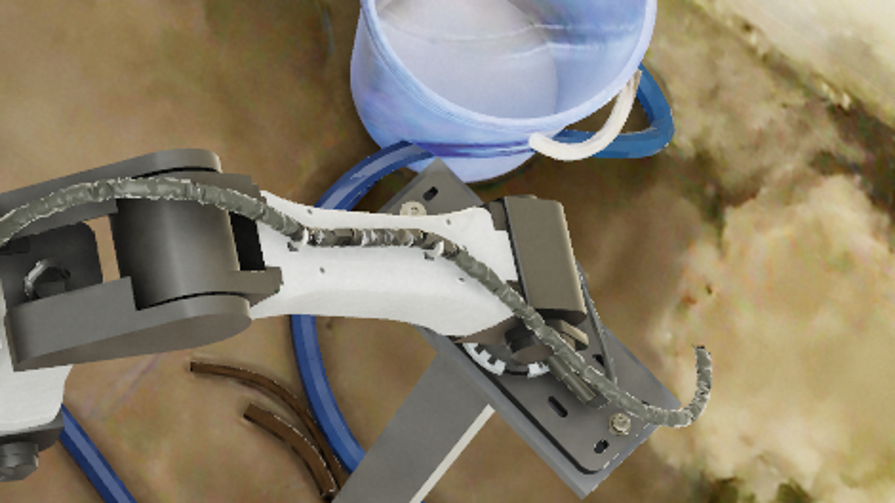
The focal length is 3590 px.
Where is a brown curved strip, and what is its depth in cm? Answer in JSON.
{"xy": [322, 479], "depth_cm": 315.5}
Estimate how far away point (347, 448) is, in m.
3.156
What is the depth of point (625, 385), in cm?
214.6
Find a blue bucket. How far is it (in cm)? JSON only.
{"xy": [446, 56], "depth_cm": 328.4}
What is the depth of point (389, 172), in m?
3.190
